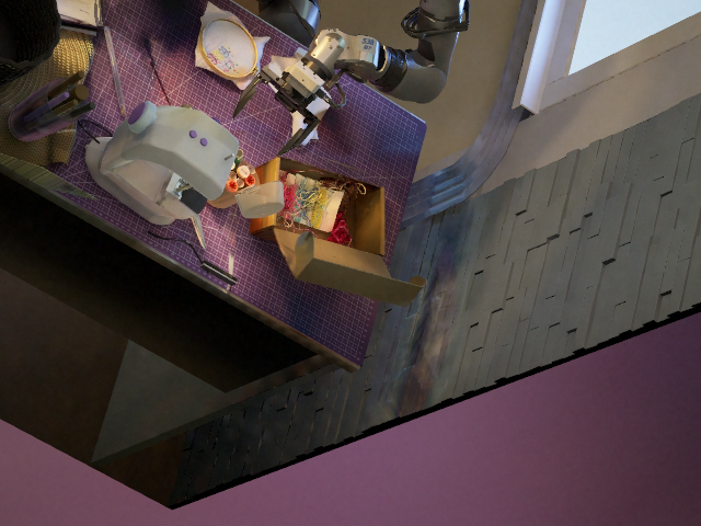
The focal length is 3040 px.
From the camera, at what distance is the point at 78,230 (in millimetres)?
4550

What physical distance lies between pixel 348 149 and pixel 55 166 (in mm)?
548

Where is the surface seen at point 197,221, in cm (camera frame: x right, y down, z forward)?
(-22.7, -6.1, 453.1)

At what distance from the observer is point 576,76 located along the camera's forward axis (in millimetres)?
4833

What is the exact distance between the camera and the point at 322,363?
469.0cm

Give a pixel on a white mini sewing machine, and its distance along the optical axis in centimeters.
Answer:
(165, 170), 445.7 centimeters

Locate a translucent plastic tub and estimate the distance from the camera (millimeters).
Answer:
(259, 196), 4459 millimeters

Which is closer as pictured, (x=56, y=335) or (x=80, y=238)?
(x=80, y=238)

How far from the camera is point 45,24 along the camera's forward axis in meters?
4.372

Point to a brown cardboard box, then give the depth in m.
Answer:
(340, 263), 4.562 m

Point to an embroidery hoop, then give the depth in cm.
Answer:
(215,45), 463.0 cm

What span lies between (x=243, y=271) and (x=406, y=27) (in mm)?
441

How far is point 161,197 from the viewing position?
4439mm

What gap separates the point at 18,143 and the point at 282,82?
1.333 ft

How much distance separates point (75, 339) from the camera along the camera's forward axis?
5.251 metres

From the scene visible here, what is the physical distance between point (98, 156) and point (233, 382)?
580 mm

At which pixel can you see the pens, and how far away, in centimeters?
(77, 92), 427.0 centimeters

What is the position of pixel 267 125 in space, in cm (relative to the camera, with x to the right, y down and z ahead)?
(-12.7, -21.1, 466.9)

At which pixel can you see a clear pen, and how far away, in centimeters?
(114, 71), 451.1 centimeters

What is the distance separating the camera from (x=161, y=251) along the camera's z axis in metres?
4.483

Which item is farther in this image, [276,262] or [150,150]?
[276,262]

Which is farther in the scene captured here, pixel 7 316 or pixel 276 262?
pixel 7 316

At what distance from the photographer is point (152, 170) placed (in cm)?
444.3
